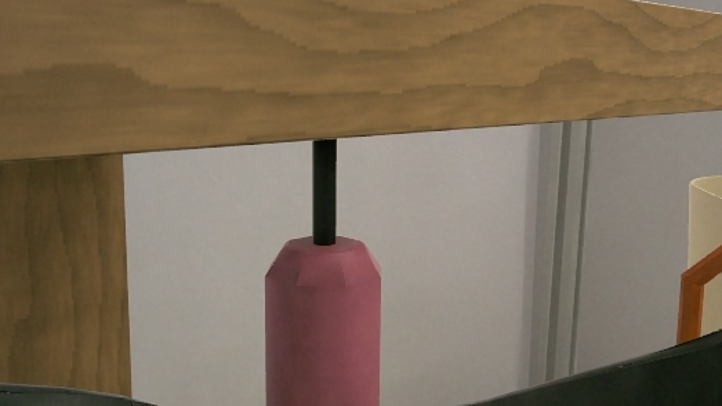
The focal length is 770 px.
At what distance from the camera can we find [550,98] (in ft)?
0.303

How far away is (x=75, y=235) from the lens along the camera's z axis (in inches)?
5.16

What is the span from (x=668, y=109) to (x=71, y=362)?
10.7 centimetres

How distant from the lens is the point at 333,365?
0.077 meters

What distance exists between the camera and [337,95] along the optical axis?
0.223 feet

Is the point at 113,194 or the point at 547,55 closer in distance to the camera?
the point at 547,55

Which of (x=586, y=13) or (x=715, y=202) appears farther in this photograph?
(x=715, y=202)

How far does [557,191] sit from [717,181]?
0.801ft

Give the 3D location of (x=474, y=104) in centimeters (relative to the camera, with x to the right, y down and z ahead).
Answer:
(1.2, -1.1, 8.2)

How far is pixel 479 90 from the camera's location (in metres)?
0.082

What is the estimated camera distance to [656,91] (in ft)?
0.368

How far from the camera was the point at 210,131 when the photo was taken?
0.059 metres

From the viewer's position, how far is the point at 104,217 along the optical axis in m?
0.134

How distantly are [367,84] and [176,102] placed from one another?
2.0cm

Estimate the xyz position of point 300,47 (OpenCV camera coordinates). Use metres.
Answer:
(-0.005, -0.013, 0.064)

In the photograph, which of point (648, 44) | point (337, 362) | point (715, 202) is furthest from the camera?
point (715, 202)

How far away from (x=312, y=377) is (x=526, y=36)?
0.146 feet
